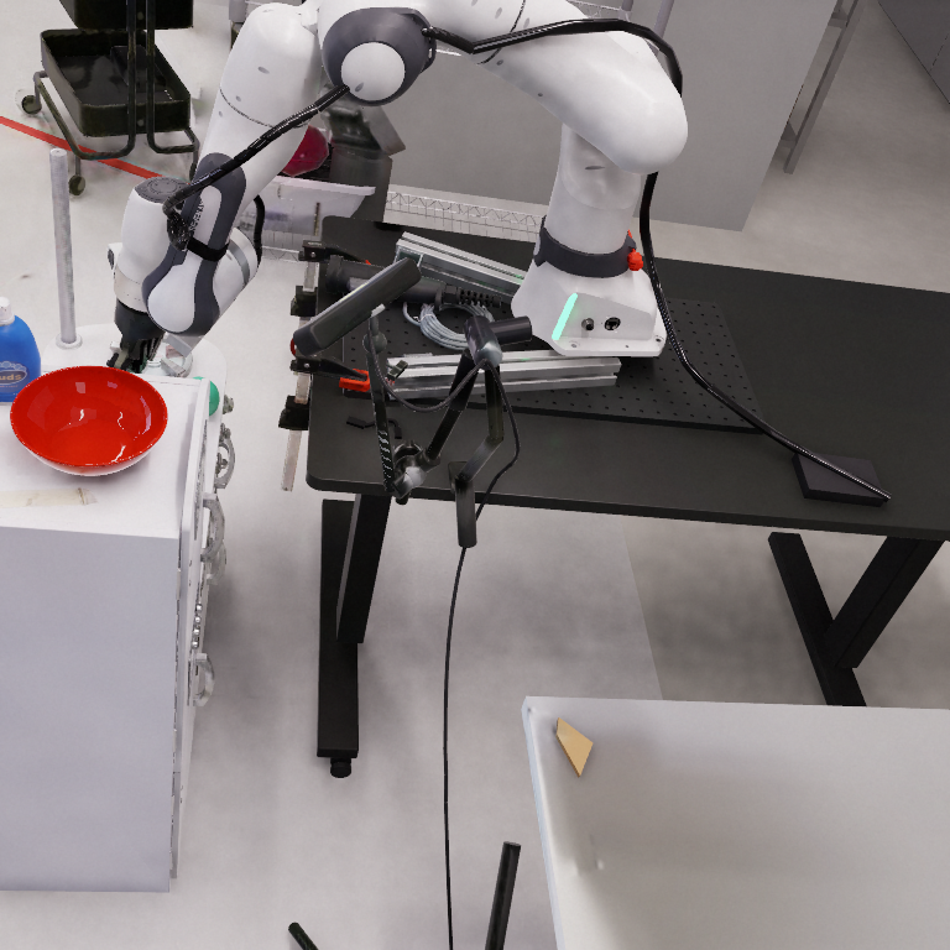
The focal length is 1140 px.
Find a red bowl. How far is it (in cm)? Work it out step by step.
Position in the image: (81, 408)
Opposite edges: (9, 420), (167, 420)
Span in pixels = 167 − 9 = 158 px
Real span ≈ 16.0 cm
Distance = focal length × real span / span in pixels = 1140 × 16.0 / 158 = 115.4 cm
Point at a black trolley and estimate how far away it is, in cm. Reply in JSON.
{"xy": [113, 76], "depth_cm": 317.9}
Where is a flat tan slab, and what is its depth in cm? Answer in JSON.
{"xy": [567, 741], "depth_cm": 122.1}
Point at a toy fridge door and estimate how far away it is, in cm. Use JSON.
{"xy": [212, 501], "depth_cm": 145.5}
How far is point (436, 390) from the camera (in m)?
1.513
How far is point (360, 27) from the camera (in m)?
1.188
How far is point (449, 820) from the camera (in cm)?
191.9
